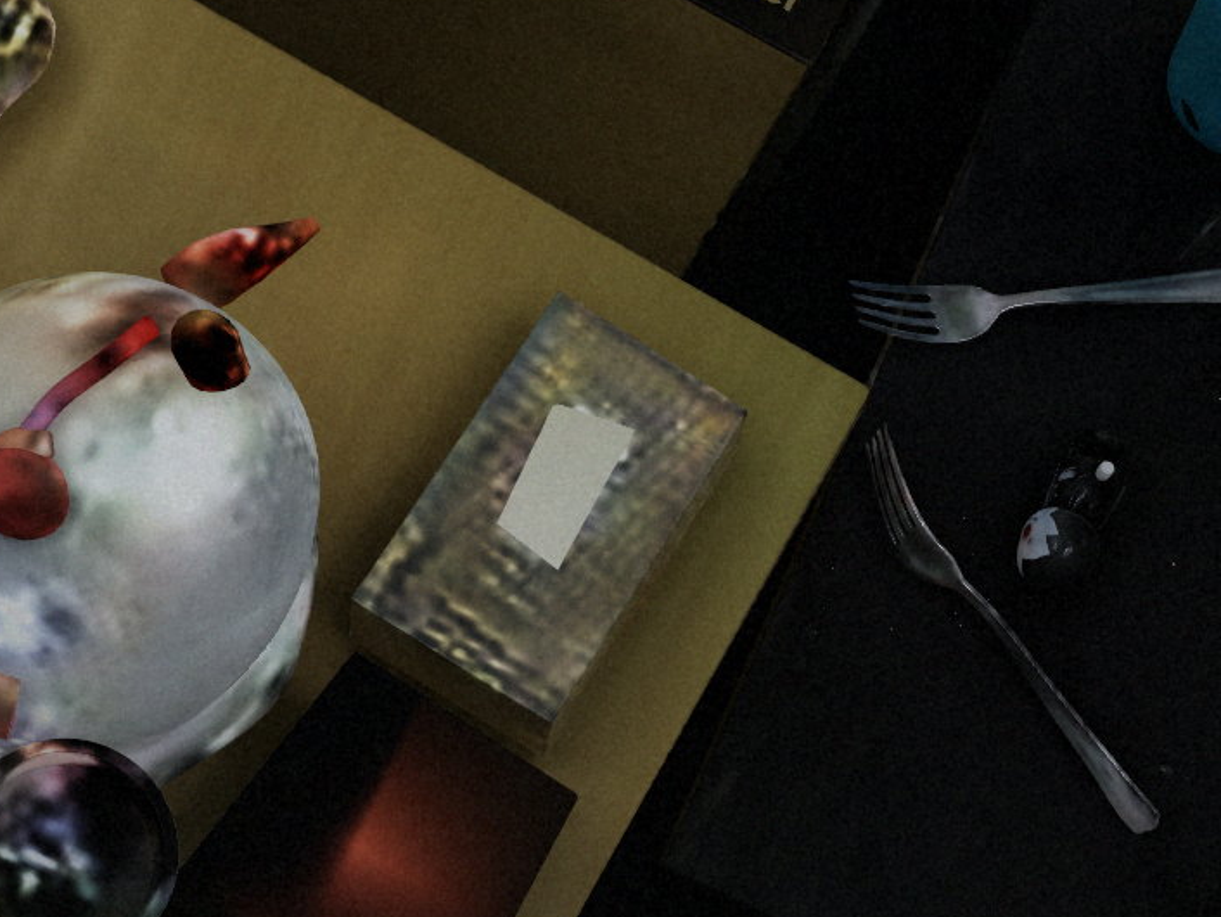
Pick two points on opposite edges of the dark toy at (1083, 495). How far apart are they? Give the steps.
Actual span ≈ 6.7 cm
Edge pixels: (1037, 589), (1114, 436)
Apparent span = √((1114 − 1037)² + (589 − 436)²) = 171 px
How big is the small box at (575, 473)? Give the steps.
Actual span ≈ 15.6 cm
Edge pixels: (438, 693), (653, 349)
Apparent span = √((653 − 438)² + (693 − 349)²) = 406 px
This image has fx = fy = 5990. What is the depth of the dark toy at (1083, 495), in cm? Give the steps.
Distance from the camera = focal length × actual span / apparent span = 5990 × 6.7 / 171 = 234.7 cm
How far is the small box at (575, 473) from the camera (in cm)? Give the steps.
Distance from the camera = focal length × actual span / apparent span = 5990 × 15.6 / 406 = 230.2 cm
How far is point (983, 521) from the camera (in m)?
2.321
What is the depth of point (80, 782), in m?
2.047
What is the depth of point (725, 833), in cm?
225.4
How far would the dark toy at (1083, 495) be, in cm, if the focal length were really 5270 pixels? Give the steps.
Distance from the camera = focal length × actual span / apparent span = 5270 × 6.7 / 171 = 206.5 cm
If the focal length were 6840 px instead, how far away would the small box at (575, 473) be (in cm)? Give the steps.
Distance from the camera = focal length × actual span / apparent span = 6840 × 15.6 / 406 = 262.8 cm
